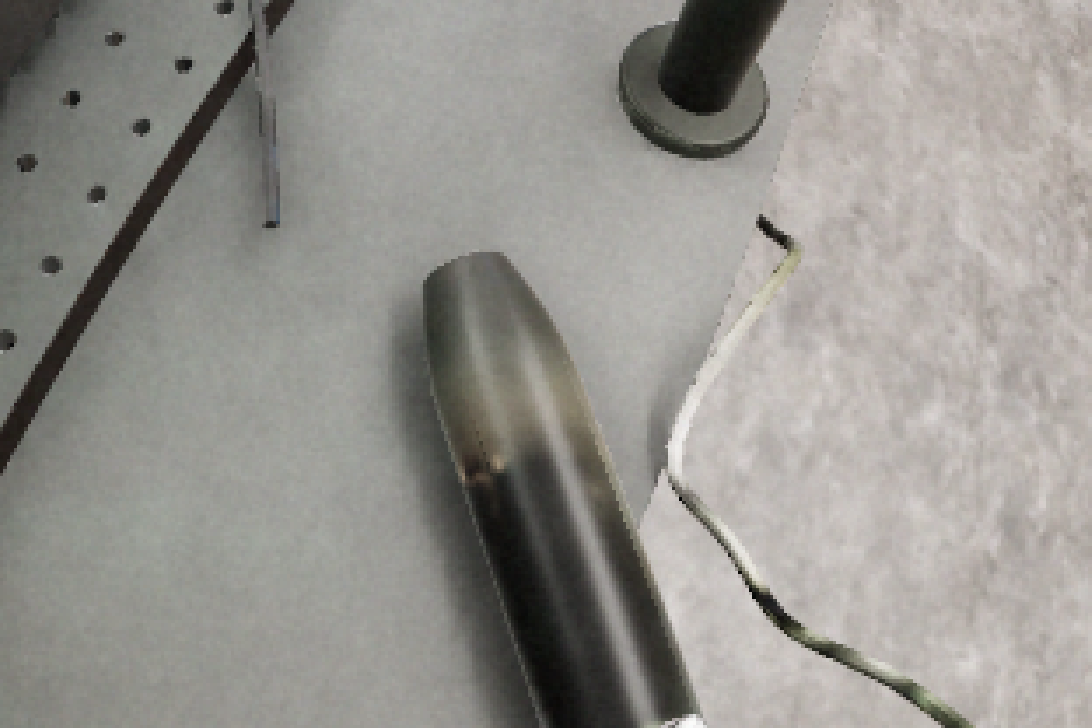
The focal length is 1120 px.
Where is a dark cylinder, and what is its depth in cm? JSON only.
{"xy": [652, 719], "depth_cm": 24.9}
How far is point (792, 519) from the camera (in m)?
1.206
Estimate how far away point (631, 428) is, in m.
0.315
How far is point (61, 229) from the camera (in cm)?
30.5
